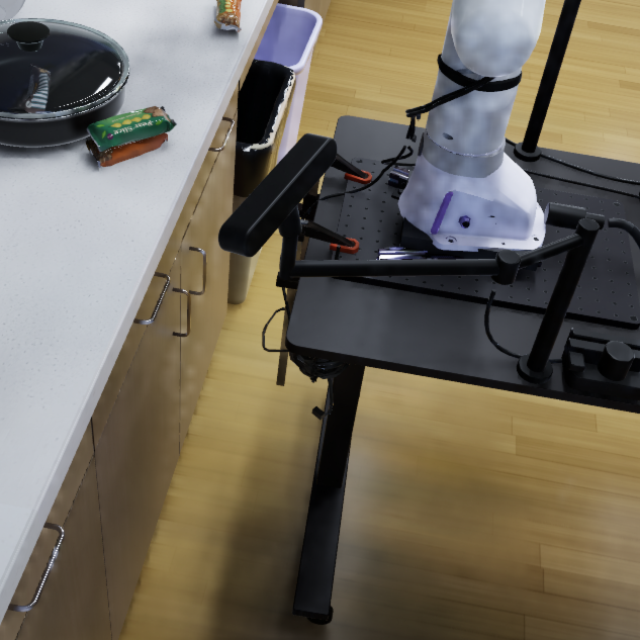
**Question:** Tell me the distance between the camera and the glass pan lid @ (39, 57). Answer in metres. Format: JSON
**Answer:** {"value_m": 1.33}

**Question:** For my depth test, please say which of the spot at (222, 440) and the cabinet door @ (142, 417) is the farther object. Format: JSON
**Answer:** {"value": "spot at (222, 440)"}

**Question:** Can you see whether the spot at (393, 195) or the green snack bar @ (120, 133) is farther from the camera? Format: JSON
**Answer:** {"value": "spot at (393, 195)"}

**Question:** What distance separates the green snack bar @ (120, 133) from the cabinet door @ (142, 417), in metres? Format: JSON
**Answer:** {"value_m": 0.44}

